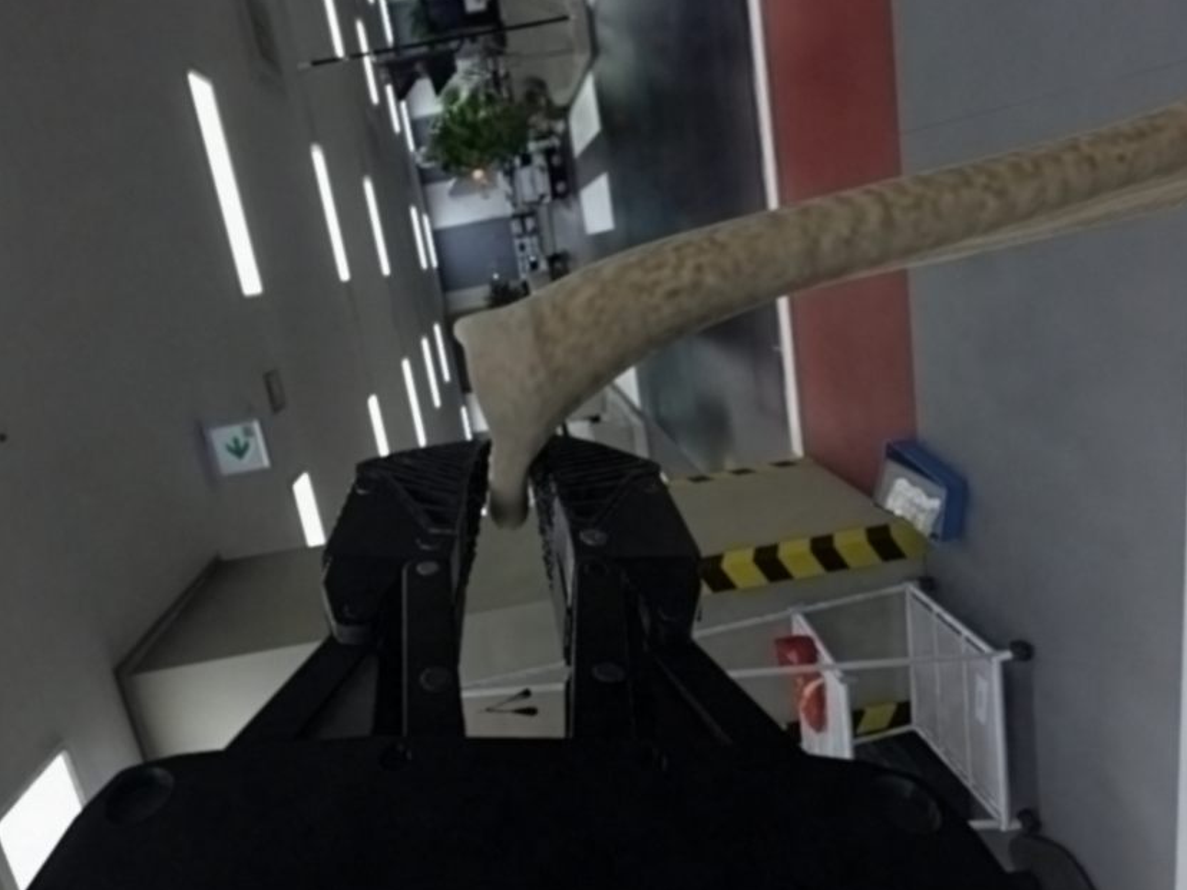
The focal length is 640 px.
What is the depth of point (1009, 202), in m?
0.130
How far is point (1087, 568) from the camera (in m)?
1.471
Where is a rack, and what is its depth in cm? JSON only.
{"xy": [823, 667], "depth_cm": 177.0}
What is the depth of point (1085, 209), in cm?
22.0
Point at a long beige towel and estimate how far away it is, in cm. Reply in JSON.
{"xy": [597, 308], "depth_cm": 13.3}
